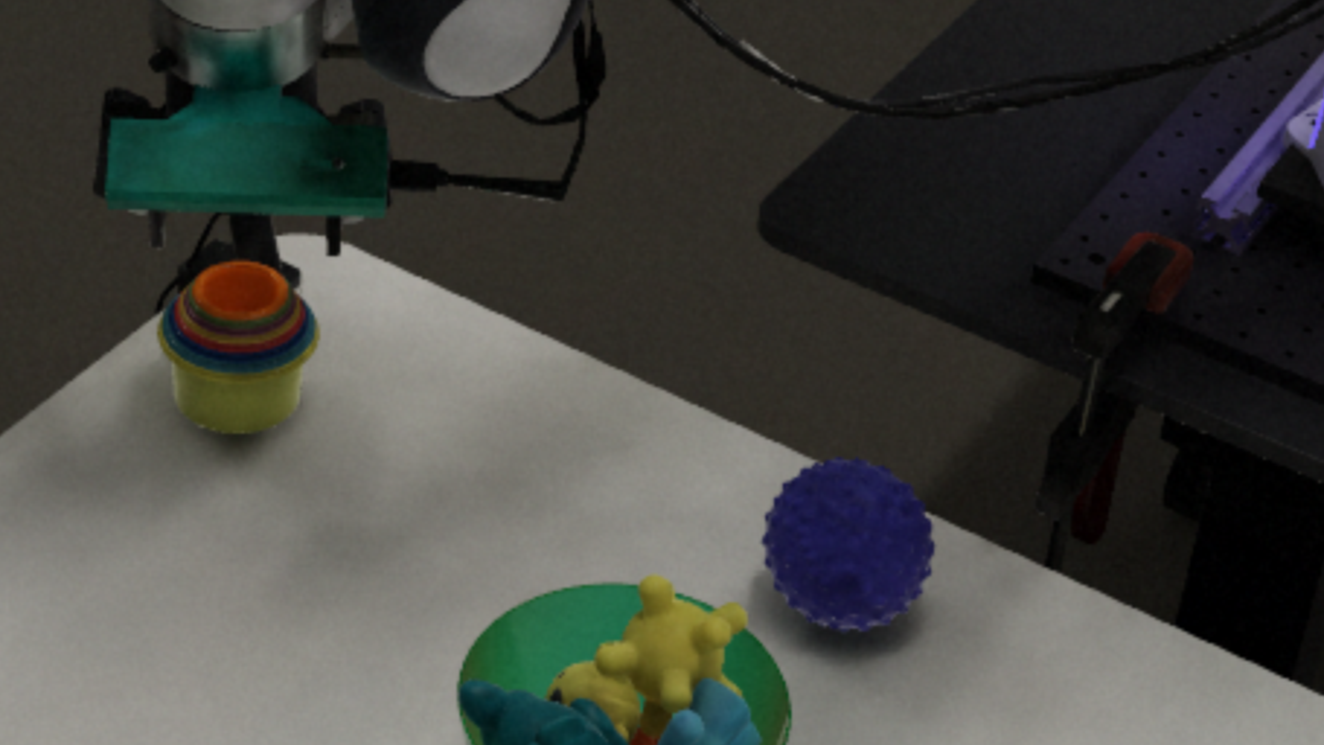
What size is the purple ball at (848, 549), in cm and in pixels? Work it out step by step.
Real size ≈ 8.5 cm
Opposite edges: (848, 459), (848, 631)
Size in the image = 631 - 459 = 172 px
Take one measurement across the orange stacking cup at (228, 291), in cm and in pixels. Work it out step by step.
Real size ≈ 5.0 cm
Opposite edges: (192, 291), (287, 291)
Size in the image = 287 - 192 = 95 px
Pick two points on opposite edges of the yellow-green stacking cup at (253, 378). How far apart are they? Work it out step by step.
Real size ≈ 7.0 cm
Opposite edges: (171, 374), (302, 381)
Size in the image = √((302 - 171)² + (381 - 374)²) = 131 px
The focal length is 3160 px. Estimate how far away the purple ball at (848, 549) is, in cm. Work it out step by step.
Distance from the camera = focal length · real size / size in the image = 3160 · 8.5 / 172 = 156.2 cm
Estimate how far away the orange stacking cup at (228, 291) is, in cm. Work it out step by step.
Distance from the camera = focal length · real size / size in the image = 3160 · 5.0 / 95 = 166.3 cm
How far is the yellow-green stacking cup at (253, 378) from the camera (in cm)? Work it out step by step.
Distance from the camera = focal length · real size / size in the image = 3160 · 7.0 / 131 = 168.9 cm
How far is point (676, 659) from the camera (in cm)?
143.4
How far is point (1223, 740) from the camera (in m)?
1.551
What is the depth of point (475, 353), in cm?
176.0
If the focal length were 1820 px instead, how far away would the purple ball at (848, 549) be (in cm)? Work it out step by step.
Distance from the camera = focal length · real size / size in the image = 1820 · 8.5 / 172 = 89.9 cm
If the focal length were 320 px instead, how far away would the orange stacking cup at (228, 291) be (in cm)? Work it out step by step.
Distance from the camera = focal length · real size / size in the image = 320 · 5.0 / 95 = 16.8 cm
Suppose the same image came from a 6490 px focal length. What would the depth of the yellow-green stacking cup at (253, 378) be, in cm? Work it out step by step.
Distance from the camera = focal length · real size / size in the image = 6490 · 7.0 / 131 = 346.8 cm
